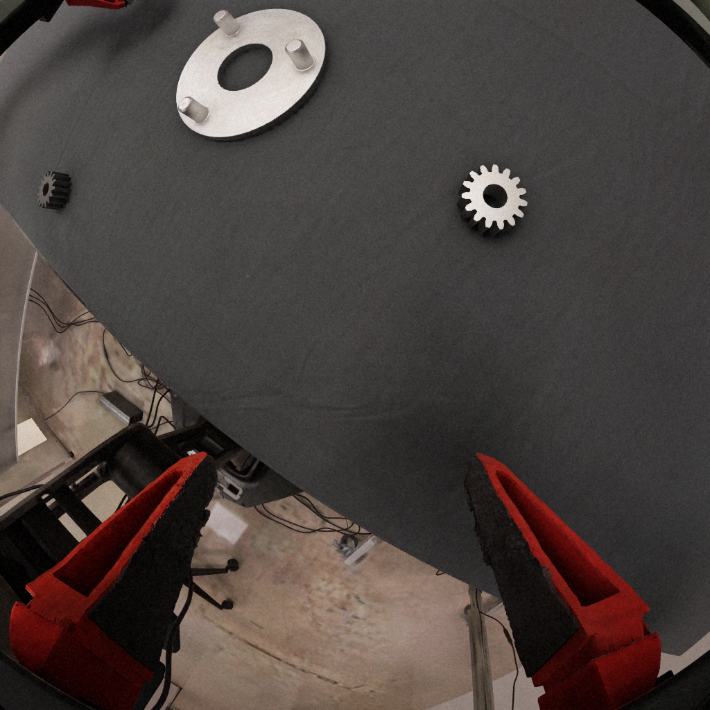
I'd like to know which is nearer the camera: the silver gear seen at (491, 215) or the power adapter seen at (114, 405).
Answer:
silver gear
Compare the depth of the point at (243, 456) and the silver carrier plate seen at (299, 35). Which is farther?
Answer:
point at (243, 456)
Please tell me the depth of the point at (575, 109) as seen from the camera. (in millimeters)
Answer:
177
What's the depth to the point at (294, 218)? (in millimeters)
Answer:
233
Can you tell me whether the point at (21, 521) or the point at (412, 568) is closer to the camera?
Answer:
point at (21, 521)
